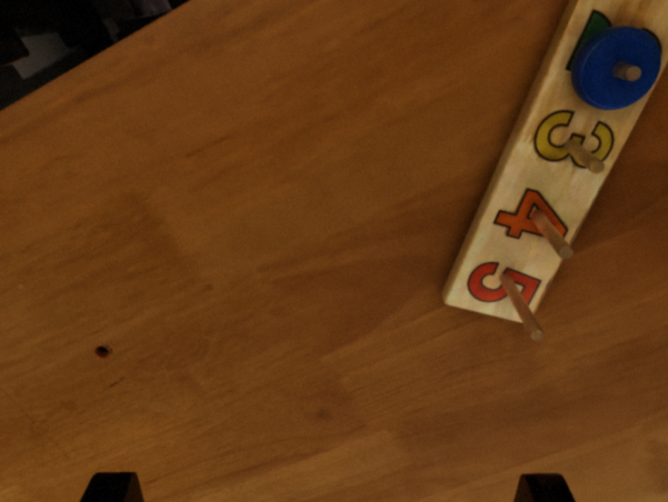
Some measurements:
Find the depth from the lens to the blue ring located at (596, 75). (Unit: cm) Seen from the camera, the blue ring located at (596, 75) lies at a depth of 22.9 centimetres.
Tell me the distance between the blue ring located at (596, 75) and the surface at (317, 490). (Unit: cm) The direct distance between the blue ring located at (596, 75) and the surface at (317, 490) works out to 33.5 centimetres.
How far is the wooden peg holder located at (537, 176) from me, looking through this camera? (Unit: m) The depth of the wooden peg holder located at (537, 176) is 0.264 metres.
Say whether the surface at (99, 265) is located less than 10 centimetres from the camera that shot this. no
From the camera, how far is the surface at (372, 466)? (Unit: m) The surface at (372, 466) lies at roughly 0.383 metres from the camera.
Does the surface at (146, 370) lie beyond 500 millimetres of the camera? no
